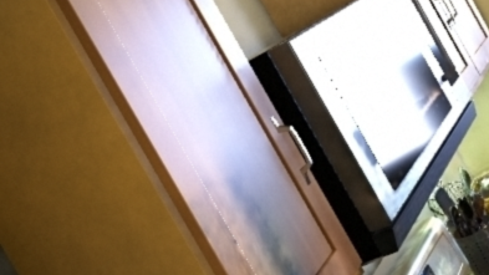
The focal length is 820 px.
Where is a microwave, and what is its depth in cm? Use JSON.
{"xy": [373, 138], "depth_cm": 151.3}
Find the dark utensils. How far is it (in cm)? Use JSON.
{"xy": [467, 215], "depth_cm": 220.0}
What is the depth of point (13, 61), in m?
1.140
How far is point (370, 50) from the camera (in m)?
1.684
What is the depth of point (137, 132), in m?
1.112
